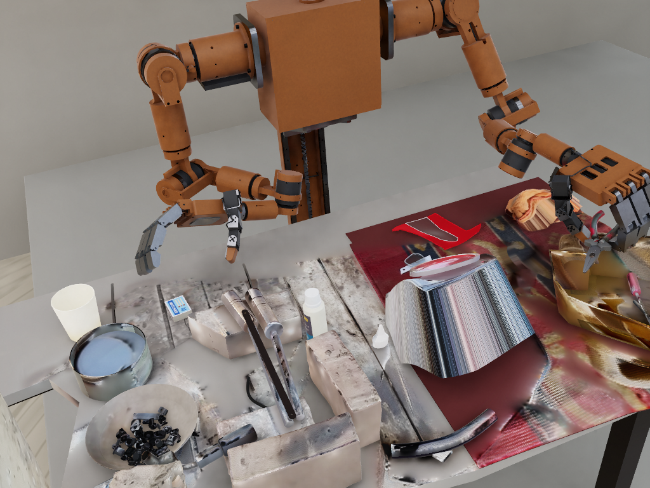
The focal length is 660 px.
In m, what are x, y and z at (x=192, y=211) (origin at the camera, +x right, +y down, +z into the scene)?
(-0.305, -0.074, 1.531)

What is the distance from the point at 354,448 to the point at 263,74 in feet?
3.252

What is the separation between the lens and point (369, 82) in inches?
68.60

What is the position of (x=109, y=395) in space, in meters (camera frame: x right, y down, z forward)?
(-0.447, 0.314, 1.375)

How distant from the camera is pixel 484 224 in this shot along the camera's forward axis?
1812mm

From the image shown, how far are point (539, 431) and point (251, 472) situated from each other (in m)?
0.548

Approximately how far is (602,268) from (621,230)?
0.239 m

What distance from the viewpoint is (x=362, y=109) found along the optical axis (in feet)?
5.832

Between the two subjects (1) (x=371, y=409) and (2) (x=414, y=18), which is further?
(2) (x=414, y=18)

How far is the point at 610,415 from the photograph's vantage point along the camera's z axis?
1.263 m

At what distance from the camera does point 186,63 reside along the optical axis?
1.565 metres

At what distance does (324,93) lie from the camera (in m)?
1.707

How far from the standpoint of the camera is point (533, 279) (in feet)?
5.270

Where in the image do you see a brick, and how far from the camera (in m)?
(324,361), 1.279 m

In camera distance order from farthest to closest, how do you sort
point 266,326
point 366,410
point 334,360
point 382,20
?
point 382,20, point 266,326, point 334,360, point 366,410

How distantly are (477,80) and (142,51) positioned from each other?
0.884m

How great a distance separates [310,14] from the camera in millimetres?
1584

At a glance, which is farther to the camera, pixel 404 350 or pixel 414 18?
pixel 414 18

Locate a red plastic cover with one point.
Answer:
(452,238)

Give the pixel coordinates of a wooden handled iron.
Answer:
(261, 308)

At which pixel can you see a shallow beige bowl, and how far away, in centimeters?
[99, 433], 128.5 centimeters
